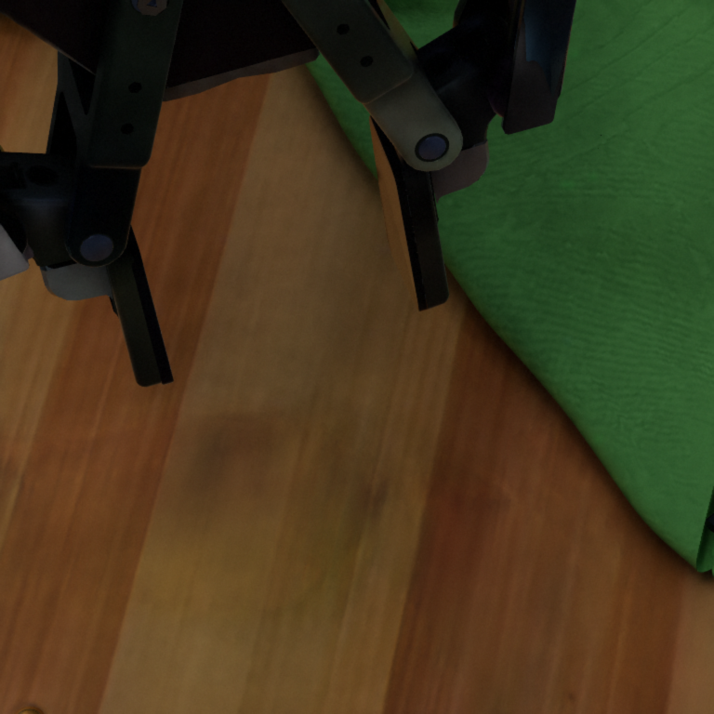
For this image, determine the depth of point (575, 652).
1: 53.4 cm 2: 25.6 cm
1: 53.4 cm
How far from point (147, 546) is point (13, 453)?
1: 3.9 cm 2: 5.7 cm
1: 3.9 cm
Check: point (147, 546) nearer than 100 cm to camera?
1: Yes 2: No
1: Yes
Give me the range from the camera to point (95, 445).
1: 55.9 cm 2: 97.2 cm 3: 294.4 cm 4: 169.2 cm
1: 55.9 cm
